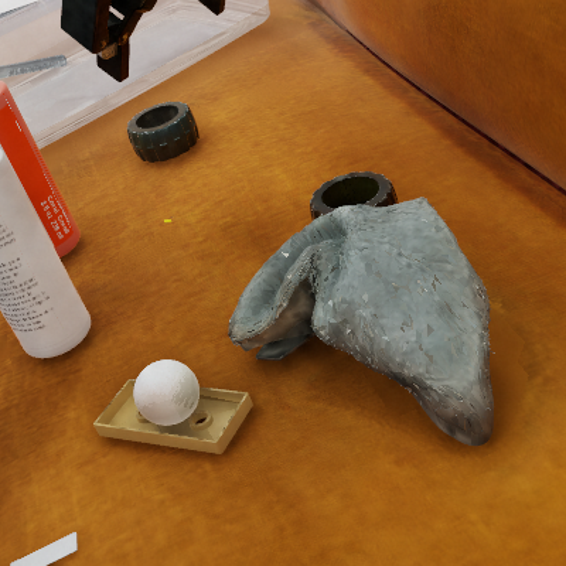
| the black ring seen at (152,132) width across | 2.4 inches |
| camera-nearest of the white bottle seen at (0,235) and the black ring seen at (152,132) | The white bottle |
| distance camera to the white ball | 20.8 inches |
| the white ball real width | 1.4 inches |
